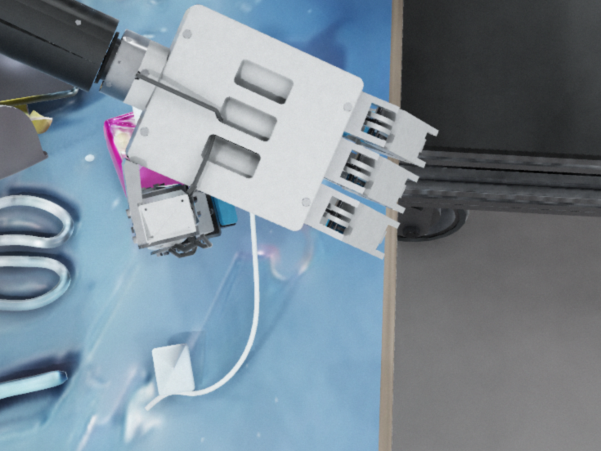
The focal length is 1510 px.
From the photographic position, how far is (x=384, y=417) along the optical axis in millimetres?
1044

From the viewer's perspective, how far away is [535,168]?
1.605 m

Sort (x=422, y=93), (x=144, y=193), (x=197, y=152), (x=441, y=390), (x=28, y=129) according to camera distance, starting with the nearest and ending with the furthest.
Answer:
(x=197, y=152) → (x=144, y=193) → (x=28, y=129) → (x=422, y=93) → (x=441, y=390)

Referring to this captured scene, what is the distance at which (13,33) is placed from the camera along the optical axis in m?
0.873

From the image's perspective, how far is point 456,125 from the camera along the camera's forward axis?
1587 millimetres

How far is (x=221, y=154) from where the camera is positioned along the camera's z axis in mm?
907

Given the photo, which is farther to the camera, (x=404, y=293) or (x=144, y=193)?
(x=404, y=293)

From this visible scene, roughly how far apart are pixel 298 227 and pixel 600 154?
0.737 metres

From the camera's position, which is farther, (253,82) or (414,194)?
(414,194)

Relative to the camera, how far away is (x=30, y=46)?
876 millimetres

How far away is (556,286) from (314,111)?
1075 mm

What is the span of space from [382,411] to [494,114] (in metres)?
0.618

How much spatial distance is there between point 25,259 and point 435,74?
2.158ft

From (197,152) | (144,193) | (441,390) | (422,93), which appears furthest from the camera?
(441,390)

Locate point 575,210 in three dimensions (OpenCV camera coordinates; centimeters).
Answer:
(30.7, -1.7, 168.2)

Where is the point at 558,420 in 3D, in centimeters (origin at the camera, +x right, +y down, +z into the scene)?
(31.5, 23.8, 184.0)

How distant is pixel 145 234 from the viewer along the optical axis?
88.9 centimetres

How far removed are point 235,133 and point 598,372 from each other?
1.079 m

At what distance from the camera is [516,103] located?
1.601 meters

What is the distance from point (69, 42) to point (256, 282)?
229 millimetres

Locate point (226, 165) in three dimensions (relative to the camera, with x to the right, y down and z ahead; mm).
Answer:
(-44, -36, 907)

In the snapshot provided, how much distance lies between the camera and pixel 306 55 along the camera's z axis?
904 mm

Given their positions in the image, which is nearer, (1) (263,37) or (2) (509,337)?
(1) (263,37)
